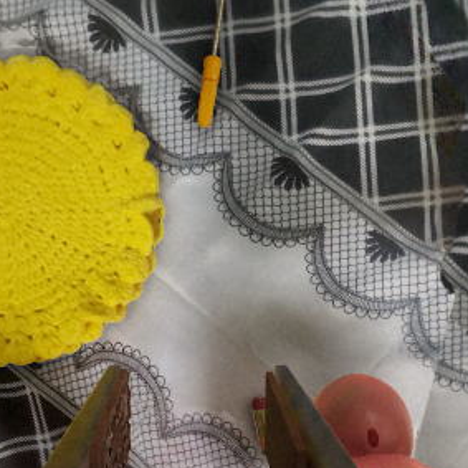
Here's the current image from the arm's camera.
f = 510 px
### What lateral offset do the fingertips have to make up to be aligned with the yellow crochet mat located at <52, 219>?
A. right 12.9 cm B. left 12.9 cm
B.

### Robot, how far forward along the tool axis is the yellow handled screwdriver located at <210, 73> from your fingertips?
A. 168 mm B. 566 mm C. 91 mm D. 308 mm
D.

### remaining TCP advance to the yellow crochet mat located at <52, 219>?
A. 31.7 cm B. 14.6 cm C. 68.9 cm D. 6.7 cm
A.

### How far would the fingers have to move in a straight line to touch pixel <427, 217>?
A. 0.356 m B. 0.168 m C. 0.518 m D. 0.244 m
A.

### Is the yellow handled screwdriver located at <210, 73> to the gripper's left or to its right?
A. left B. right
B.

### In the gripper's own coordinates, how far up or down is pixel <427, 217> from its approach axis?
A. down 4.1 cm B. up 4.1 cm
B.

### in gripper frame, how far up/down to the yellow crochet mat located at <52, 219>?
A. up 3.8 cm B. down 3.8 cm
A.

